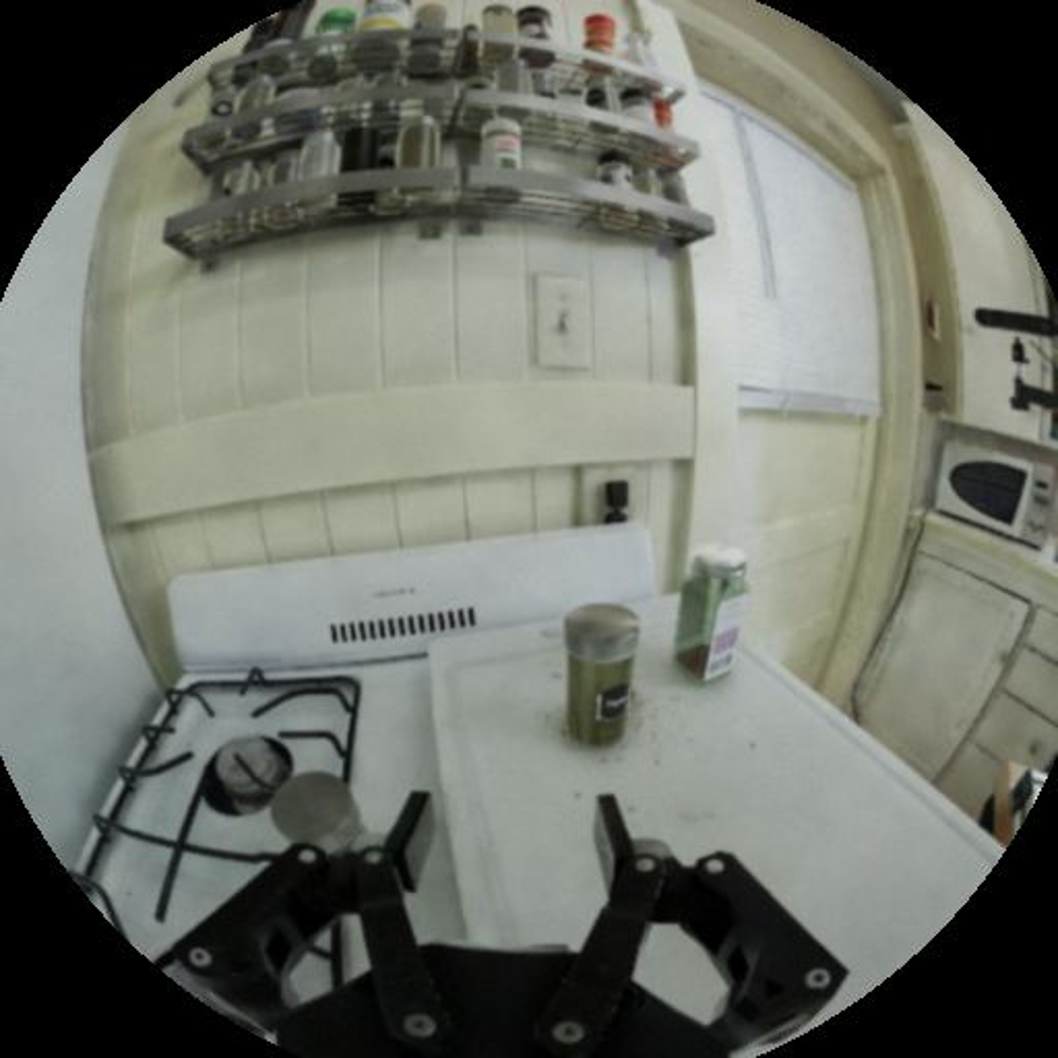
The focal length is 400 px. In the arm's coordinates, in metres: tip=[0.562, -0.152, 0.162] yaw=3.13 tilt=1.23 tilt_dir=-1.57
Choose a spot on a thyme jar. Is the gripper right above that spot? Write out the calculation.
Thyme jar: pixel (608, 682)
Where the gripper would land: (522, 873)
Offset right in the picture ~ 0.050 m
Offset up in the picture ~ 0.085 m
Picture right, in the arm's axes = (cos(yaw), sin(yaw)) = (cos(3.13), sin(3.13)) = (-1.000, 0.012)
Picture up, in the arm's axes = (-sin(yaw), cos(yaw)) = (-0.012, -1.000)
Move = offset right * picture right + offset up * picture up = 0.050 * (-1.000, 0.012) + 0.085 * (-0.012, -1.000) = (-0.051, -0.084) m
Target = tip + move = (0.562, -0.152) + (-0.051, -0.084) = (0.511, -0.236) m
Distance to move = sqrt((-0.051)**2 + (-0.084)**2) = 0.098 m
Lined up (within 0.02 m)? 0.098 >= 0.02, so no
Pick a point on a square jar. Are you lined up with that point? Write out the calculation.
Square jar: pixel (707, 598)
Where the gripper would land: (522, 873)
Offset right in the picture ~ 0.131 m
Offset up in the picture ~ 0.141 m
Picture right, in the arm's axes = (cos(yaw), sin(yaw)) = (cos(3.13), sin(3.13)) = (-1.000, 0.012)
Picture up, in the arm's axes = (-sin(yaw), cos(yaw)) = (-0.012, -1.000)
Move = offset right * picture right + offset up * picture up = 0.131 * (-1.000, 0.012) + 0.141 * (-0.012, -1.000) = (-0.133, -0.139) m
Target = tip + move = (0.562, -0.152) + (-0.133, -0.139) = (0.429, -0.291) m
Distance to move = sqrt((-0.133)**2 + (-0.139)**2) = 0.192 m
Lined up (within 0.02 m)? 0.192 >= 0.02, so no
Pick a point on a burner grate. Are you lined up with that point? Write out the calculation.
Burner grate: pixel (182, 693)
Where the gripper would land: (522, 873)
Offset right in the picture ~ -0.344 m
Offset up in the picture ~ 0.117 m
Picture right, in the arm's axes = (cos(yaw), sin(yaw)) = (cos(3.13), sin(3.13)) = (-1.000, 0.012)
Picture up, in the arm's axes = (-sin(yaw), cos(yaw)) = (-0.012, -1.000)
Move = offset right * picture right + offset up * picture up = -0.344 * (-1.000, 0.012) + 0.117 * (-0.012, -1.000) = (0.343, -0.121) m
Target = tip + move = (0.562, -0.152) + (0.343, -0.121) = (0.905, -0.273) m
Distance to move = sqrt(0.343**2 + (-0.121)**2) = 0.364 m
Lined up (within 0.02 m)? 0.364 >= 0.02, so no
